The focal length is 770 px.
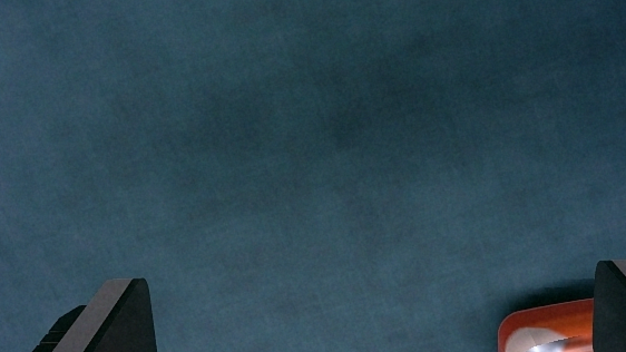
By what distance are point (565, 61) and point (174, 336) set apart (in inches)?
5.28

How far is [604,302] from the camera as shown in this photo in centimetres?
14.0

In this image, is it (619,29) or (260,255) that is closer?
(619,29)

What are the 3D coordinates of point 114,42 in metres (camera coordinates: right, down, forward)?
(-0.052, -0.035, 0.204)

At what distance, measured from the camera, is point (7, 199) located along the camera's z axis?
0.714 feet

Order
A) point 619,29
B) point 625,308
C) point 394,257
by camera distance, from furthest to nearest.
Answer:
point 394,257 → point 619,29 → point 625,308

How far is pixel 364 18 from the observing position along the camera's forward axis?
0.199 m

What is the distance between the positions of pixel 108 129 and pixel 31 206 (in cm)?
3.3

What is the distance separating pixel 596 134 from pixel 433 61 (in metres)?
0.048

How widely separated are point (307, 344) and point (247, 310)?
0.020m

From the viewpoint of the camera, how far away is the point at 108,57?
205mm

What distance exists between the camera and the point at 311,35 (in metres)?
0.201

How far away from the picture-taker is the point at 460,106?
204 mm

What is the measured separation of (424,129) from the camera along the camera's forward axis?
206 mm

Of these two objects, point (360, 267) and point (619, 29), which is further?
point (360, 267)

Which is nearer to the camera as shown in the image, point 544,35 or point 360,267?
point 544,35

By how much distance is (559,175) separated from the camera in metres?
0.207

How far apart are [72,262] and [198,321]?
0.040 metres

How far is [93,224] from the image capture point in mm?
218

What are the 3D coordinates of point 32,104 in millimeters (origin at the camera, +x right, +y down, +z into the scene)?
(-76, -19, 210)

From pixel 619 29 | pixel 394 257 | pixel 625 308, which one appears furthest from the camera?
pixel 394 257

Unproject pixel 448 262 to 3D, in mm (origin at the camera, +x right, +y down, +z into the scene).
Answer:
(38, 24, 216)

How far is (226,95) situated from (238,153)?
16 millimetres
